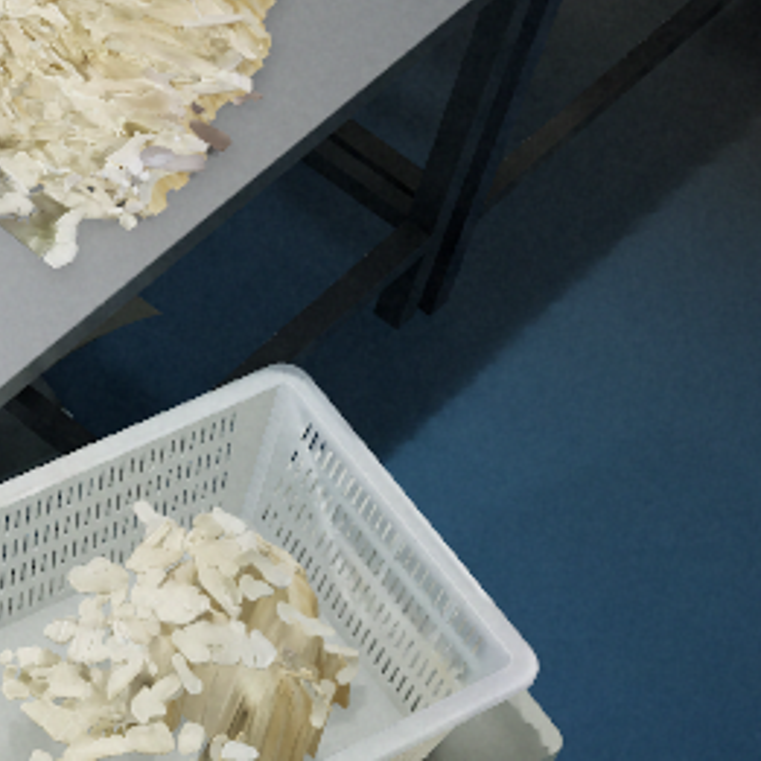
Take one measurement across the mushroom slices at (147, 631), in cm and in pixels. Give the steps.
Physical size ≈ 27.1 cm
Edge pixels: (44, 631), (335, 631)
Apparent size = 335 − 44 = 291 px
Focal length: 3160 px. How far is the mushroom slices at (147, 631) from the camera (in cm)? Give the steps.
Depth = focal length × physical size ÷ apparent size = 3160 × 27.1 ÷ 291 = 294.3 cm
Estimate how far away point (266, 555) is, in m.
2.98
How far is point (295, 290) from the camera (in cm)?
412.2
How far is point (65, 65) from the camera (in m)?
3.26
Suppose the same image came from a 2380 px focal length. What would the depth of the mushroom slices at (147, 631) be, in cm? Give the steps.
Depth = focal length × physical size ÷ apparent size = 2380 × 27.1 ÷ 291 = 221.6 cm
